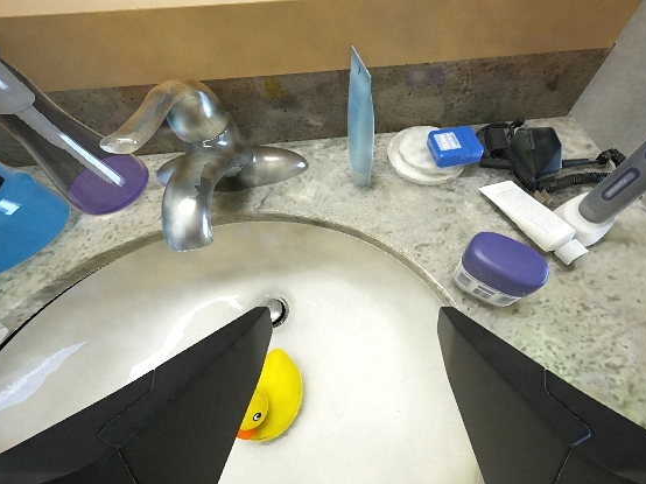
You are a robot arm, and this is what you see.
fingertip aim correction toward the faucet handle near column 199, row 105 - 13.1 centimetres left; 8.1 centimetres up
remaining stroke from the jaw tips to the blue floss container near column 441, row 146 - 23.1 centimetres
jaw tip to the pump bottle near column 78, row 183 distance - 31.9 centimetres
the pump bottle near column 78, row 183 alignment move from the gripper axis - 26.1 centimetres left; 1.7 centimetres up
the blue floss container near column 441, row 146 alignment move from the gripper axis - 8.5 centimetres right; 4.8 centimetres up
